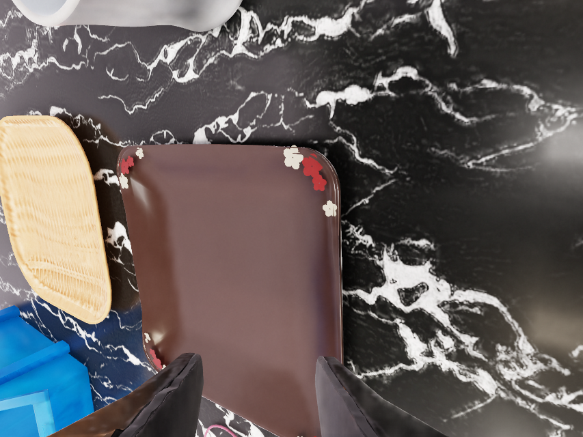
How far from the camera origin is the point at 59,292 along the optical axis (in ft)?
1.406

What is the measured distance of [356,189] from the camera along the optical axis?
20.9 centimetres

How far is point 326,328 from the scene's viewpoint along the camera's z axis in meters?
0.225

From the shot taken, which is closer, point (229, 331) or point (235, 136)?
point (235, 136)

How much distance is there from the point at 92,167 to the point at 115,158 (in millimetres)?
39

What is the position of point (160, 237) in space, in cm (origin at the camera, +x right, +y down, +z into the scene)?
(-9.9, 1.5, 30.3)

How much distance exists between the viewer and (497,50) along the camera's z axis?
0.161 meters

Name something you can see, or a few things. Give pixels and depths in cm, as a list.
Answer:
- light tan basket [68, 243]: 40.3 cm

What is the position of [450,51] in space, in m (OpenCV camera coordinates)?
(0.065, -0.068, 0.170)

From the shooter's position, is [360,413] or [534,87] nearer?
[360,413]

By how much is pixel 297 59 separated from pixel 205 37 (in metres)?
0.068

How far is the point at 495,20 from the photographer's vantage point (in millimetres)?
158

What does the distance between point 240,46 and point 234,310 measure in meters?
0.170

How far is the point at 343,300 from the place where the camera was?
230mm

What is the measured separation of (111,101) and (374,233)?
232 millimetres

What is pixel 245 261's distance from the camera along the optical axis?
26.2 cm

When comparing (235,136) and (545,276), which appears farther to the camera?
(235,136)

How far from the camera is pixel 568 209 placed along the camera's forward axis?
16.0 cm
